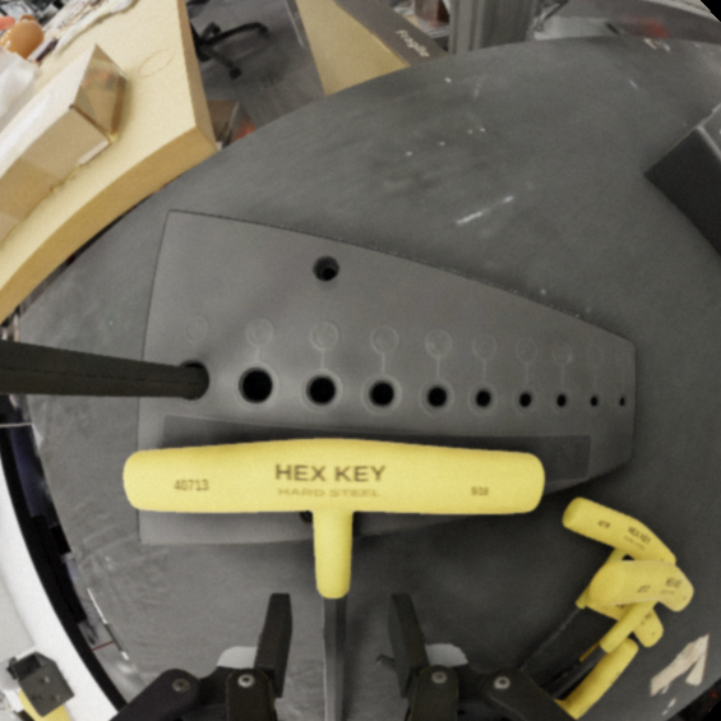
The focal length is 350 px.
With the gripper as reference, the small cardboard box at (42, 139) sits to the left.
Along the tool axis, the small cardboard box at (42, 139) sits beyond the tool tip by 4 cm.
Distance from the claw tips to the spot at pixel (336, 323) is estimated at 11 cm.
In the wrist view, the vertical jog that puts the tool tip in line with the small cardboard box at (42, 139) is 23 cm up.
Only counting the approach direction, the spot at pixel (437, 334) is forward of the fingertip plane by 1 cm.
The camera sees the spot at pixel (351, 637) at a depth of 13 cm.
To line up with the spot at pixel (437, 334), the gripper must shift right.
In the camera picture, the vertical way to aim at the spot at pixel (437, 334) is up.
